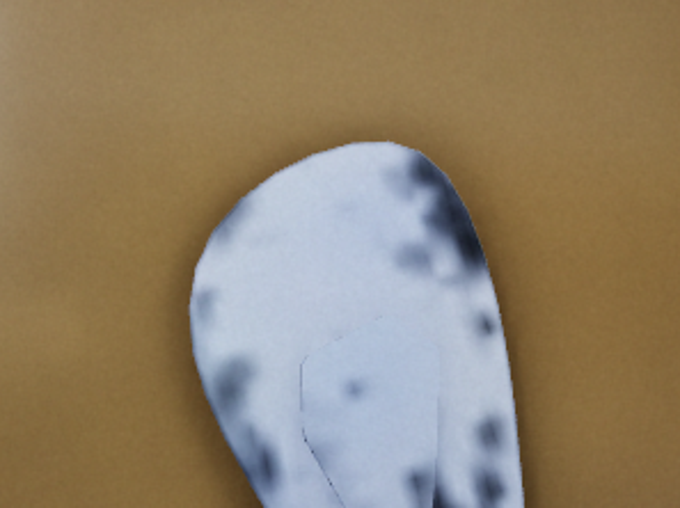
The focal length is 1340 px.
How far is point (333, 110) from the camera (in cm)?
22.1
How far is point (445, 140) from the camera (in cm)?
22.0
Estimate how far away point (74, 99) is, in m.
0.221
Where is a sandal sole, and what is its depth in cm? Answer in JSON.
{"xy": [365, 362], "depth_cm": 20.4}
